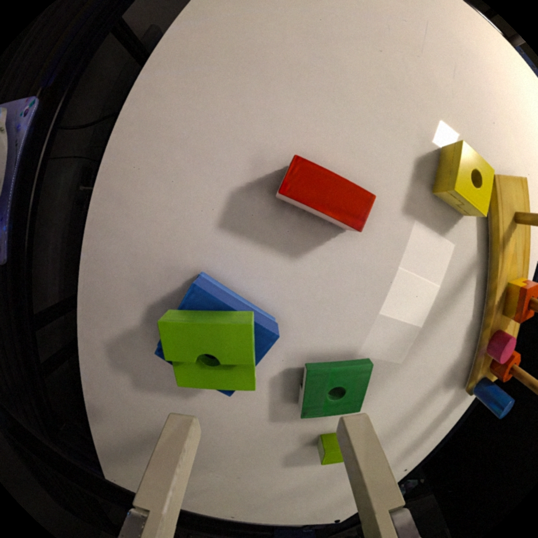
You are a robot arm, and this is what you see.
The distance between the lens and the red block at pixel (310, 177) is 137 millimeters.
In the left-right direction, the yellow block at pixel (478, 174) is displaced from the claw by 183 millimeters to the right.
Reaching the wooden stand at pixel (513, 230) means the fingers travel 265 millimeters to the right, 118 millimeters up and 70 millimeters forward.
